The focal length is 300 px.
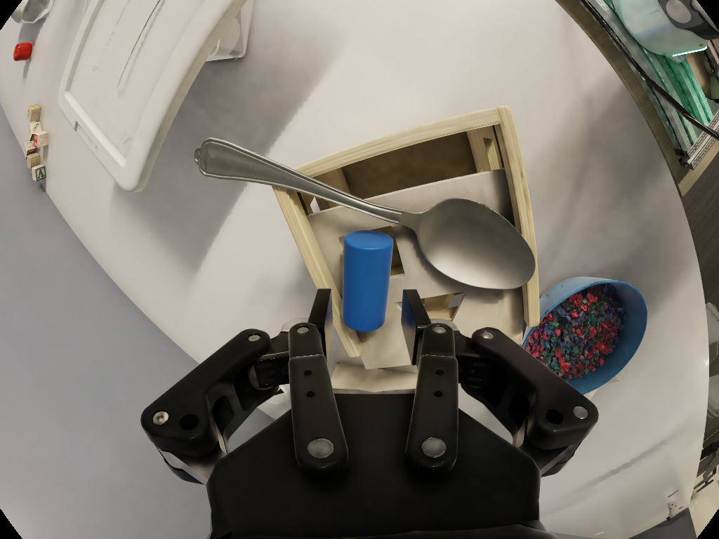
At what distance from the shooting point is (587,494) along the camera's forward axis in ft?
1.834

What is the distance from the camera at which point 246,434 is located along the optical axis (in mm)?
475

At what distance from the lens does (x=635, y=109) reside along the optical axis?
0.189 meters

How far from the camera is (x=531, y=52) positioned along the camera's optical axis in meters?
0.199

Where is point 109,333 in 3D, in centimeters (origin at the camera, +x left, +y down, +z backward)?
(45.7, 11.8, -40.1)

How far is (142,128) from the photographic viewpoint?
6.96 inches

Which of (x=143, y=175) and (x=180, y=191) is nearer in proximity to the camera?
(x=143, y=175)

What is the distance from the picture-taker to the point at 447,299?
0.233m

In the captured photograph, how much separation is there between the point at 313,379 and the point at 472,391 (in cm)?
6.7

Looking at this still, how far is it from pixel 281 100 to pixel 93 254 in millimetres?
531

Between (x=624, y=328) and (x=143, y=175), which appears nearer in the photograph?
(x=143, y=175)

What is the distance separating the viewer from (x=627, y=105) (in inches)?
7.49

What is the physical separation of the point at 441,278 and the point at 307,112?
0.701ft

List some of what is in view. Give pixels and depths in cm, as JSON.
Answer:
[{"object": "white lid", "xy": [101, 89], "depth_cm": 16.8}, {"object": "metal utensil", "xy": [467, 234], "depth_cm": 17.0}, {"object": "blue bowl", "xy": [585, 384], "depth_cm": 29.1}]

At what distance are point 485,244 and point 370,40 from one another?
0.223m

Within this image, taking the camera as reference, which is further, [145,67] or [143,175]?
[143,175]

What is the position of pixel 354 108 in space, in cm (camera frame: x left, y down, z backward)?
(0.5, -15.8, -26.2)

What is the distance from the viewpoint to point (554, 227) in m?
0.273
